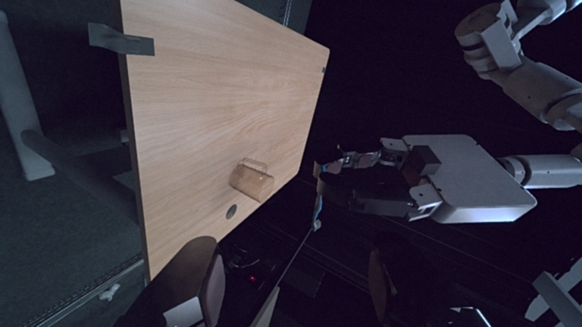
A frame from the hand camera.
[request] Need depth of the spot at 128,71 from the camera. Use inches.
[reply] 10.6 in.
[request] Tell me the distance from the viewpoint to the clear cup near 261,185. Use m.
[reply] 0.525 m.
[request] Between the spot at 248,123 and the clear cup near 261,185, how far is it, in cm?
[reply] 16.5 cm.
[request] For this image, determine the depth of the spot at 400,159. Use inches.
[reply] 14.6 in.
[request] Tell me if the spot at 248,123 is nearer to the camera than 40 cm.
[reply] No.
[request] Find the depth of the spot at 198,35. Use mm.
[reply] 335 mm.
